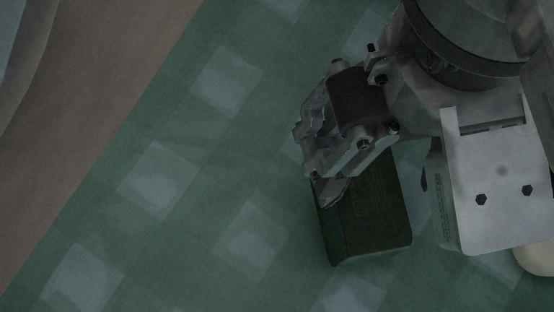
Q: Depth estimate for pixel (398, 107), please. Give it in meters. Tell me briefly.
A: Estimated at 0.48 metres.
Q: From the camera, how far is pixel (440, 88)? Give it in meters. Tell me briefly.
A: About 0.46 metres.
Q: Which is closer to the camera if you compare pixel (18, 19) and pixel (314, 160)? Answer in a sentence.
A: I'd say pixel (18, 19).
Q: Looking at this photo, what's the depth of pixel (539, 185)? Give it in meters. Tell me briefly.
A: 0.47 metres.
